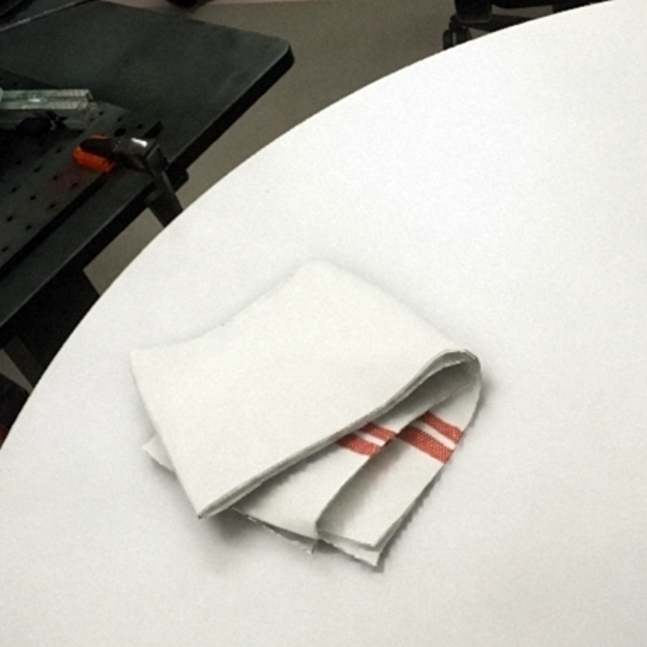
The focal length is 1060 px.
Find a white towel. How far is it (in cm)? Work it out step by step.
Location: (327, 396)
Endpoints: (216, 514), (372, 283)
Size in the image = √((372 − 216)² + (514 − 283)²) = 279 px
Physical size ≈ 17.3 cm
Depth = focal length × physical size / size in the image = 1060 × 17.3 / 279 = 65.7 cm
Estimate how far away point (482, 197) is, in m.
0.734
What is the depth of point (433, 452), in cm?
59.5
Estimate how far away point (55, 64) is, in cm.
101.1
